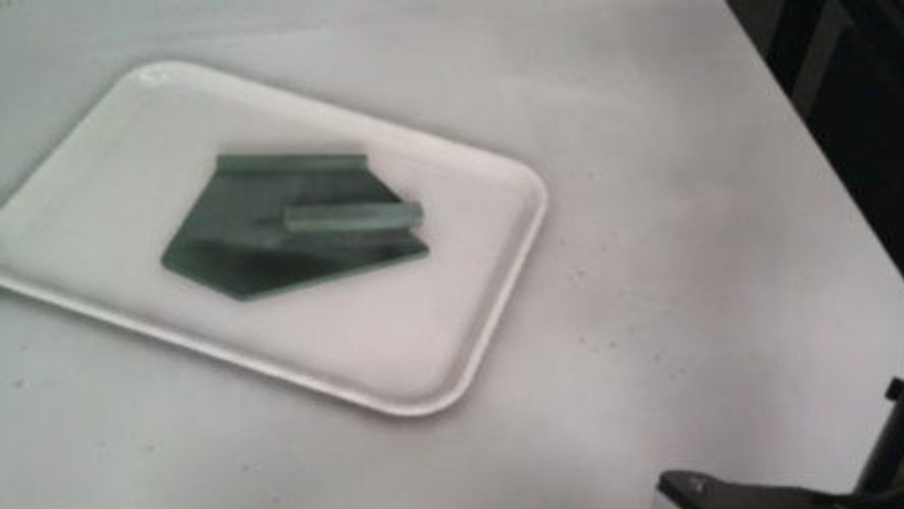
Input: Grasp planning: width of the dark green scoop at x=235, y=249, in centimeters?
Output: The breadth of the dark green scoop at x=235, y=249 is about 11.8 centimetres.
Input: How far does the white tray at x=485, y=224 sit from the dark green scoop at x=235, y=249, in centimeters?
Output: The straight-line distance between the dark green scoop at x=235, y=249 and the white tray at x=485, y=224 is 13.6 centimetres.
Input: Estimate depth: the white tray at x=485, y=224. Give it in centimeters.
Output: The white tray at x=485, y=224 appears at a camera distance of 66.9 centimetres.
Input: For this image, determine the depth of the dark green scoop at x=235, y=249. Give it in centimeters.
Output: In camera coordinates, the dark green scoop at x=235, y=249 has a depth of 62.7 centimetres.
